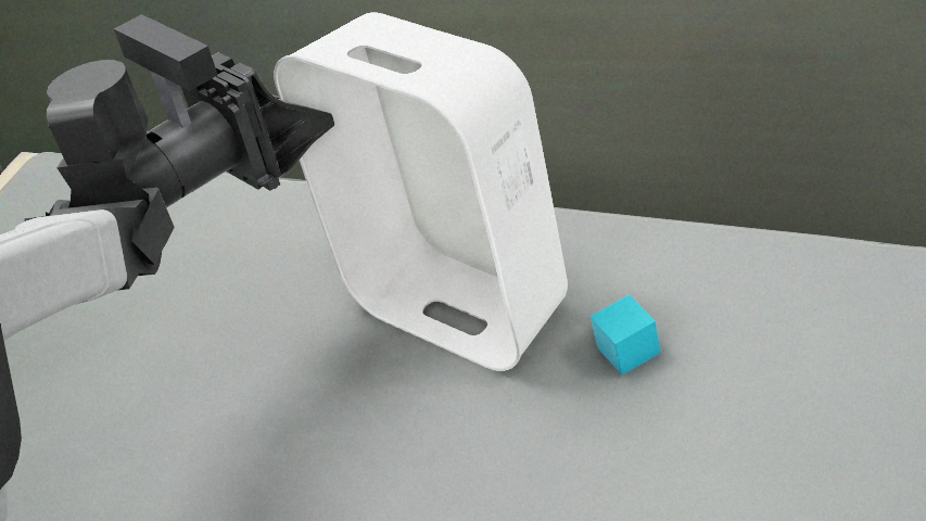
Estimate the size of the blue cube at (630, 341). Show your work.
Actual size ≈ 5.5 cm
Edge pixels: (610, 306), (643, 363)
Size in pixels = √((643 − 610)² + (363 − 306)²) = 66 px
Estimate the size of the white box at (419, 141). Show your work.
Actual size ≈ 31.7 cm
Edge pixels: (378, 13), (494, 370)
Size in pixels = √((494 − 378)² + (370 − 13)²) = 375 px
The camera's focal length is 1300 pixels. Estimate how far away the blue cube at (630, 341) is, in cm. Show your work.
Distance = focal length × actual size ÷ size in pixels = 1300 × 5.5 ÷ 66 = 108.3 cm
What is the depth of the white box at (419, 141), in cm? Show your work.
Distance = focal length × actual size ÷ size in pixels = 1300 × 31.7 ÷ 375 = 109.9 cm
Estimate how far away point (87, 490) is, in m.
1.093
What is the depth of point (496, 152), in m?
0.978
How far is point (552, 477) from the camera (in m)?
1.017
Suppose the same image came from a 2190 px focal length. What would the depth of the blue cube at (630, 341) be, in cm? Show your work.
Distance = focal length × actual size ÷ size in pixels = 2190 × 5.5 ÷ 66 = 182.5 cm
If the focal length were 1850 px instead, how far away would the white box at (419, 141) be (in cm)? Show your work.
Distance = focal length × actual size ÷ size in pixels = 1850 × 31.7 ÷ 375 = 156.4 cm
